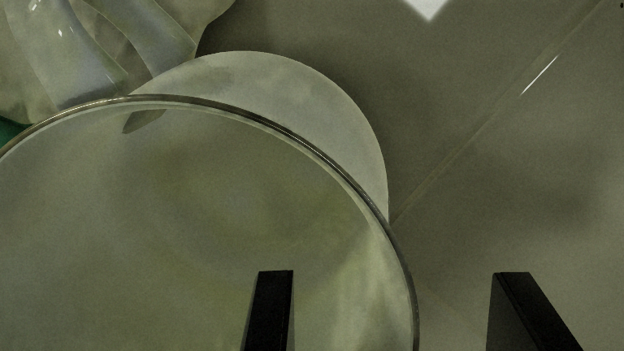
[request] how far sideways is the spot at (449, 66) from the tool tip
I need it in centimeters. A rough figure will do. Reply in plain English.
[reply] Looks like 3 centimeters to the right.
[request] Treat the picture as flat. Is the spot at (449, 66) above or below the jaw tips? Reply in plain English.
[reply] In the picture, the spot at (449, 66) is above the jaw tips.
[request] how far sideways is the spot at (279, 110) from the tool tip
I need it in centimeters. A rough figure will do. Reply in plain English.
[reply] Looks like 2 centimeters to the left.
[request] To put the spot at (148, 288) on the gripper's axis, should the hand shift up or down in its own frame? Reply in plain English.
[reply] Move down.
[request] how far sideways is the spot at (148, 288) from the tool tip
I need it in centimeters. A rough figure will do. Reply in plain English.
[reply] Looks like 6 centimeters to the left.
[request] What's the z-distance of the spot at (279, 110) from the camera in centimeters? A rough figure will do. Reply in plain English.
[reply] The depth is 14 centimeters.
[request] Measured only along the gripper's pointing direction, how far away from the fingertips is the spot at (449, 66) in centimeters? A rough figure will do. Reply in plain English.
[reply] Estimated 9 centimeters.
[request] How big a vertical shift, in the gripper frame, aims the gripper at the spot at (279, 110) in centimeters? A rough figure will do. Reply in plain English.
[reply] Move 4 centimeters up.
